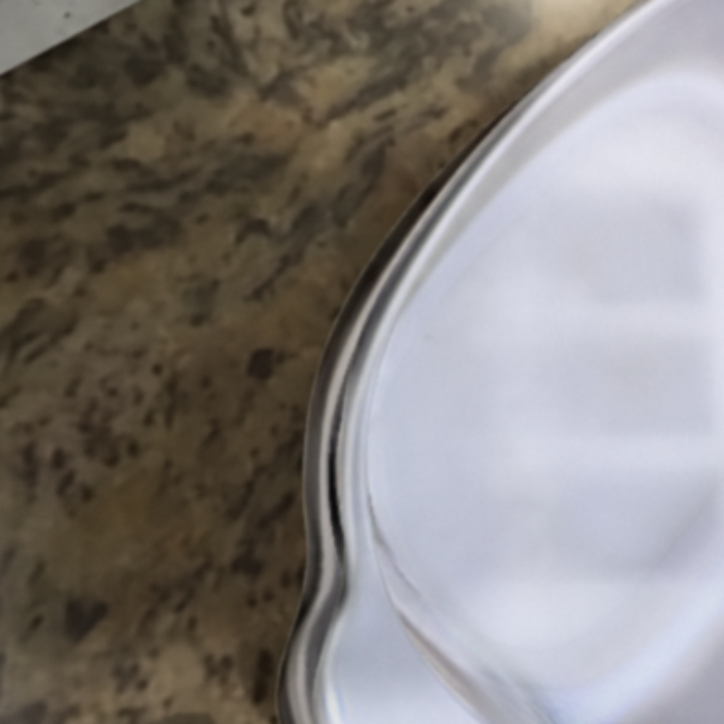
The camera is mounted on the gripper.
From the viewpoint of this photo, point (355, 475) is 18.2 centimetres away.
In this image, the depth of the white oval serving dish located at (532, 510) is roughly 25.3 centimetres.
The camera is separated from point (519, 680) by 24.1 centimetres.
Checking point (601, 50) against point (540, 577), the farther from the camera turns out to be point (540, 577).
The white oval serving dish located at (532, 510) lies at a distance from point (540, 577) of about 1.6 centimetres.
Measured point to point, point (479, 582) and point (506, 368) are 5.1 centimetres apart.
